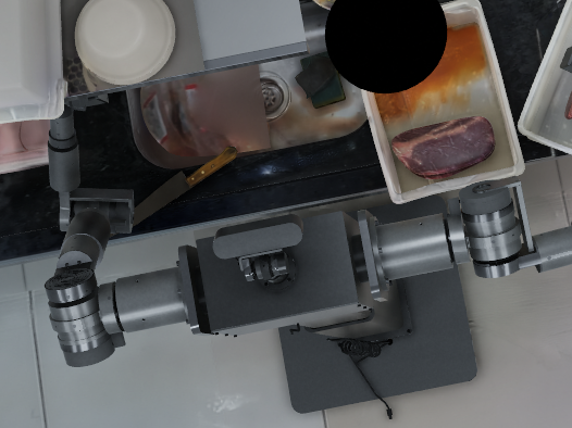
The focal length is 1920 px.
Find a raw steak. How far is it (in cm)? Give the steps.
Location: (458, 135)
Edges: (398, 158), (494, 136)
Span in the image = sqrt((494 - 398)^2 + (158 - 136)^2) = 98 px
Real span ≈ 21.0 cm
Distance from the camera = focal length * real span / span in the image = 1920 * 21.0 / 98 = 411.4 cm
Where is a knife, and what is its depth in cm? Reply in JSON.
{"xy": [150, 205], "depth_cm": 413.6}
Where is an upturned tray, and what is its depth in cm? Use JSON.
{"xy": [9, 32], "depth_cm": 345.6}
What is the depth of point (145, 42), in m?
3.472
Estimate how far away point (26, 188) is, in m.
4.169
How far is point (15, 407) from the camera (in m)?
4.967
